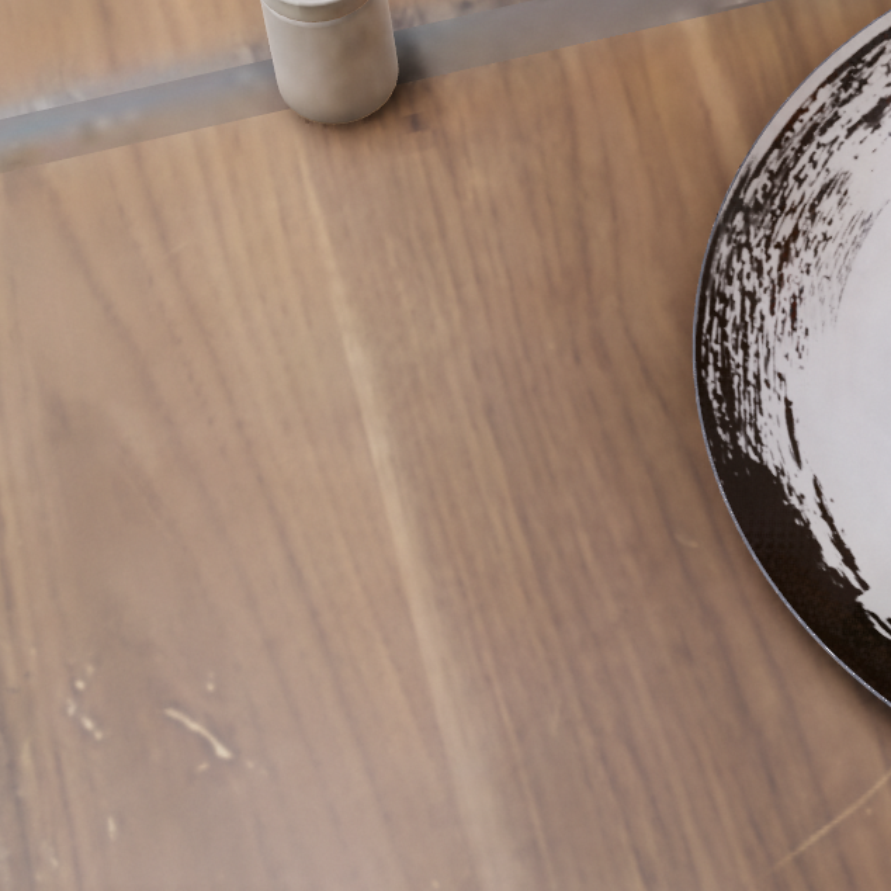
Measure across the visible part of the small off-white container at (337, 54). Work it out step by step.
Real size ≈ 3.2 cm
Opposite edges: (274, 65), (394, 46)
Size in pixels = sqrt((394 - 274)^2 + (65 - 46)^2) = 121 px
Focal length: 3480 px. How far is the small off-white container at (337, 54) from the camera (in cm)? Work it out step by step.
Depth = focal length * real size / size in pixels = 3480 * 3.2 / 121 = 92.0 cm
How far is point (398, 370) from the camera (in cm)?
87.4
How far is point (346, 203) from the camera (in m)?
0.905
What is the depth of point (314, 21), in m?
0.881
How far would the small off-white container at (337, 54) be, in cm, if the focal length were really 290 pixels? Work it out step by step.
Depth = focal length * real size / size in pixels = 290 * 3.2 / 121 = 7.7 cm
